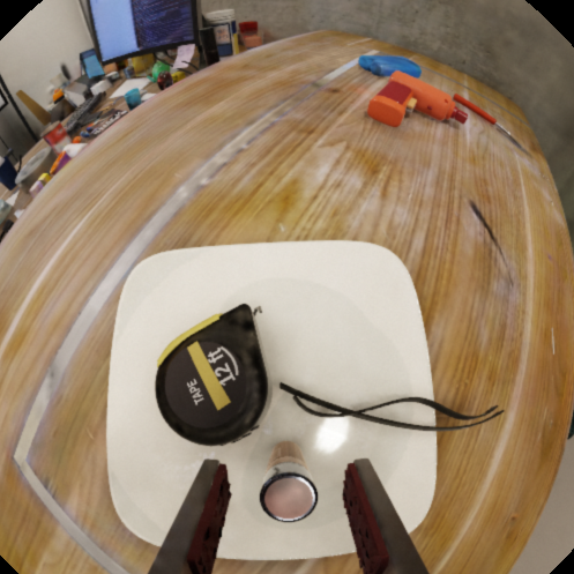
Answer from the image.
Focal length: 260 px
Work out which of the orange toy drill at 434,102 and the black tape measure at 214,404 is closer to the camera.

the black tape measure

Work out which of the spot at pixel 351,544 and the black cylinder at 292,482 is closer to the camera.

the black cylinder at 292,482

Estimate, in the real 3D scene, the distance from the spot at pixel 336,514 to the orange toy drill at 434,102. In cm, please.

48.8 cm

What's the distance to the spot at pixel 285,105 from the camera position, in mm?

307 mm

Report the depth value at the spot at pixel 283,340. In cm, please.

16.4 cm

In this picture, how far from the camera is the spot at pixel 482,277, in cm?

19.6 cm

